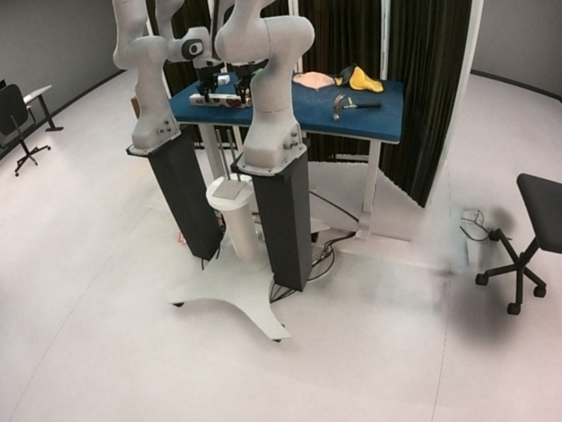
Please tell me the depth of the long white box @ column 228, row 101 as seen from the camera. Give it in mm.

1180 mm

The pink cloth @ column 318, row 79 is how far from the camera? Give it in mm.

1314 mm

Work out which of the point at column 246, row 34 and the point at column 267, row 237 is closer to the camera.

The point at column 246, row 34

